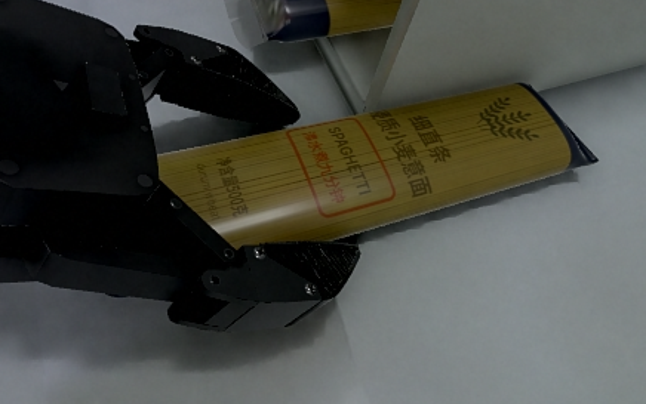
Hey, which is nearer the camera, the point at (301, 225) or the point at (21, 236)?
The point at (21, 236)
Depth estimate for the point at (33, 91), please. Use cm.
13.1 centimetres
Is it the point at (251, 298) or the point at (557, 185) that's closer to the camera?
The point at (251, 298)
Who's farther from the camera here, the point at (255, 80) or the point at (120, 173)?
The point at (255, 80)
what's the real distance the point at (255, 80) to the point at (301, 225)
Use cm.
8.3 centimetres
